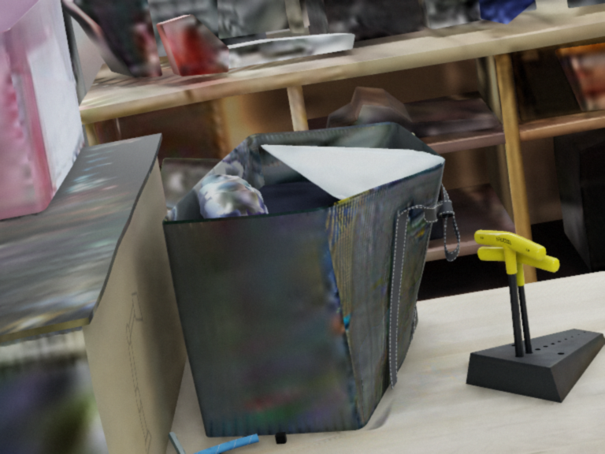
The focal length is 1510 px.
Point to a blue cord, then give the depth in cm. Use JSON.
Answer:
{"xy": [223, 446], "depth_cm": 198.9}

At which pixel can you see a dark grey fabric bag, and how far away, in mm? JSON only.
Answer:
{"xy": [306, 335], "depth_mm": 1963}

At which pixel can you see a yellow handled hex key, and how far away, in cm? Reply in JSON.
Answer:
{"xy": [489, 239], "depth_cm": 200.5}

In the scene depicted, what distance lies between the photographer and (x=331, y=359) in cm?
197.1

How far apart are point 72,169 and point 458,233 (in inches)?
22.36

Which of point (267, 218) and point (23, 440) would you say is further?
point (267, 218)

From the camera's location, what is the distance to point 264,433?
202.3cm

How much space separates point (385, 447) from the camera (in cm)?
193.4

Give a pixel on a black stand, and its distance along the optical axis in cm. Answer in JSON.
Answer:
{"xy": [552, 354], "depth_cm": 203.3}

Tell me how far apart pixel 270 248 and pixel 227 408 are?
0.240 m

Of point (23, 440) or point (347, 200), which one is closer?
point (23, 440)

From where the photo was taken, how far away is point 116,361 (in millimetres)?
1771

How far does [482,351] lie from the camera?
2.059 metres

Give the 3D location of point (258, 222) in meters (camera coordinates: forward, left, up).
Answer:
(1.927, 0.056, 0.006)

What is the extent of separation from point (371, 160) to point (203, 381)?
1.246 feet

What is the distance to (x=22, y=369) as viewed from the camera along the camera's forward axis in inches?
63.20

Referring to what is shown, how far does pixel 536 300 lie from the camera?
7.643 feet

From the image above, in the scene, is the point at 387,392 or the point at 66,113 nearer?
the point at 387,392

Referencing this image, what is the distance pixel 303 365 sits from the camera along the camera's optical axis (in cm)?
197.8

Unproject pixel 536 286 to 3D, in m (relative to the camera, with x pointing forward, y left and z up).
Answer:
(2.386, -0.369, -0.094)

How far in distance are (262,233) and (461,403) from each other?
14.14 inches
